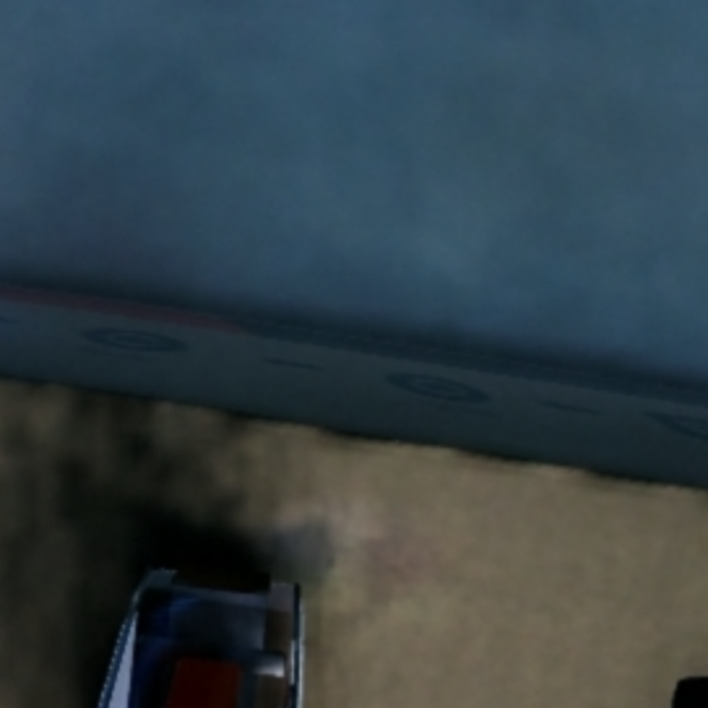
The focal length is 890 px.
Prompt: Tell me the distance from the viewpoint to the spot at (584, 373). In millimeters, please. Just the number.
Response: 265

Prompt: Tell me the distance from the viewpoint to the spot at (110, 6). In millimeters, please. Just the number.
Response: 244

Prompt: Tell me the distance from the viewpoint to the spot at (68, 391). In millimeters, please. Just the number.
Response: 129

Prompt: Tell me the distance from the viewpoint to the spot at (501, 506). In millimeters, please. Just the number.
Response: 136

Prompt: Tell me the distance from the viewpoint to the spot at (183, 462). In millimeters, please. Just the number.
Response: 132

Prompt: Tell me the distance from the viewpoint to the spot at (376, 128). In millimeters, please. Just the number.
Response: 252

